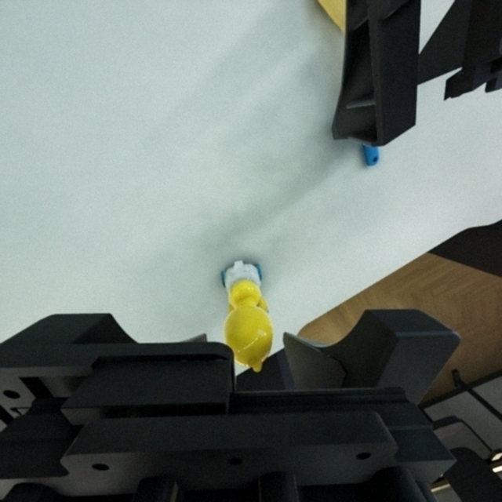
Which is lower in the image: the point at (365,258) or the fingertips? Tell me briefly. The fingertips are lower in the image.
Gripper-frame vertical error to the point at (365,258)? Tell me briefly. It's 3.3 cm up.
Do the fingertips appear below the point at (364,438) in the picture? No.
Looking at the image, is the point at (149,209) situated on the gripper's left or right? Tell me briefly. It's left for the point at (149,209).
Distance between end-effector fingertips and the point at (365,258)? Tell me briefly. About 22.6 cm from the point at (365,258).
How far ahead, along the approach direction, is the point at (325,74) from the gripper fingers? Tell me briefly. 8.9 cm.
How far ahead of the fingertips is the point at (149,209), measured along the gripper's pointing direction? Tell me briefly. 8.0 cm in the pointing direction.
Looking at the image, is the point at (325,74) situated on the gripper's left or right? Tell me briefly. That's right.
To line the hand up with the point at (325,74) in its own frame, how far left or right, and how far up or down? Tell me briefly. Move 8.2 cm right and 24.1 cm up.
